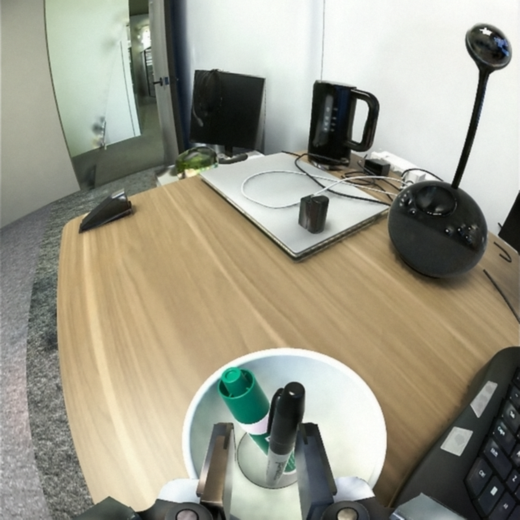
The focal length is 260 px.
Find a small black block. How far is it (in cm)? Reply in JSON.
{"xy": [310, 218], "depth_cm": 32.5}
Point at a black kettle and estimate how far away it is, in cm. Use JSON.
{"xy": [336, 115], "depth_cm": 46.3}
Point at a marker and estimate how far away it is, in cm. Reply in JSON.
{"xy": [280, 463], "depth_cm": 10.1}
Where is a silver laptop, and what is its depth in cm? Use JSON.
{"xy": [341, 207], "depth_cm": 38.9}
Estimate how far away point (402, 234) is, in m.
0.283
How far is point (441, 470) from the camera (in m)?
0.110
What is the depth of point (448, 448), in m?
0.120
